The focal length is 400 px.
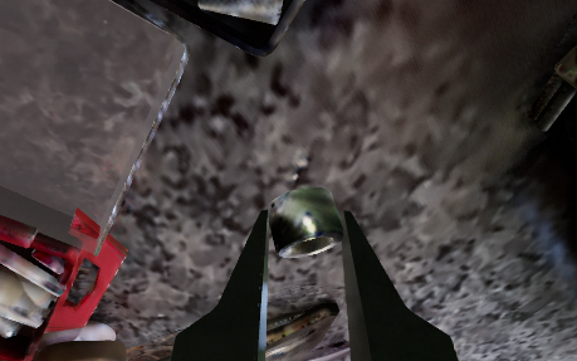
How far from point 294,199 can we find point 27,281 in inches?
5.02

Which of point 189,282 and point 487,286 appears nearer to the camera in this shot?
point 189,282

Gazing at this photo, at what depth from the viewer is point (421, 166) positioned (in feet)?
0.535

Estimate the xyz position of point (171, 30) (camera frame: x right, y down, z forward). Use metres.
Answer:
(-0.033, -0.042, 0.112)

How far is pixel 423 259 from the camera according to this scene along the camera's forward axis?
0.650 feet

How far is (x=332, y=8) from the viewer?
12.3 cm

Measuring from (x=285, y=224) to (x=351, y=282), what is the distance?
0.018 m

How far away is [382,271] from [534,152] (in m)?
0.128

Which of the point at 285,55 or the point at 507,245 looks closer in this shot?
the point at 285,55

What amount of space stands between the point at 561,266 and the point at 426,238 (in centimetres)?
8.3

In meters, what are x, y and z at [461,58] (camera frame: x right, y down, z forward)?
(0.060, -0.042, 0.136)

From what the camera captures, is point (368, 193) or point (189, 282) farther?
point (189, 282)

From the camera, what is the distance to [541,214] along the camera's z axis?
0.185 m

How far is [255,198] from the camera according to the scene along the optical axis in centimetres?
16.6

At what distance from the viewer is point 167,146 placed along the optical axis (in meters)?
0.148

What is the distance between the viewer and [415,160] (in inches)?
6.33

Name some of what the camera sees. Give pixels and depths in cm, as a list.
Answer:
- orange handled pliers [302,341]: 21.4 cm
- loose socket [296,216]: 8.4 cm

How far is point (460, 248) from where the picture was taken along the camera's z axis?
19.5 centimetres
